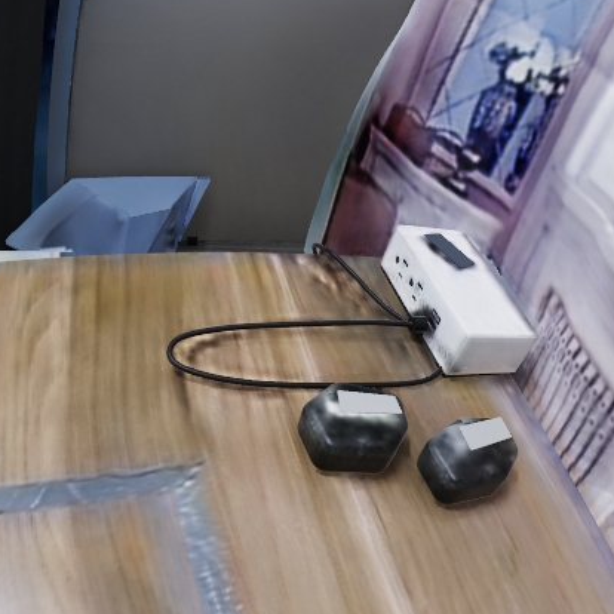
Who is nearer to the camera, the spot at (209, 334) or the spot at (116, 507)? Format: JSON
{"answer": "spot at (116, 507)"}

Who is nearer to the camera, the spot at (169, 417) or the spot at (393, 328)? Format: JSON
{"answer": "spot at (169, 417)"}

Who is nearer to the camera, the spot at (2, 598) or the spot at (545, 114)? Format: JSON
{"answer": "spot at (2, 598)"}

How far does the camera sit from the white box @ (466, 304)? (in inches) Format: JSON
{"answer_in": 18.1}

